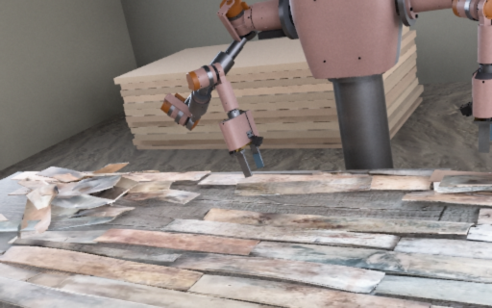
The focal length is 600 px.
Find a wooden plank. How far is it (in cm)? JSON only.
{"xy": [326, 185], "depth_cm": 175.3}
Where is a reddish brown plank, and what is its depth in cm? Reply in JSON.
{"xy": [192, 242], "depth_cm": 156.9}
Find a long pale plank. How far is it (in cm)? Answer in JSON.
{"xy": [294, 236], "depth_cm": 148.8}
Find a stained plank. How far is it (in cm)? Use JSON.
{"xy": [327, 224], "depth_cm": 152.2}
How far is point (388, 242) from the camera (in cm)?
138.4
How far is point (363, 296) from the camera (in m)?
1.208
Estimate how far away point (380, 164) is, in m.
1.912
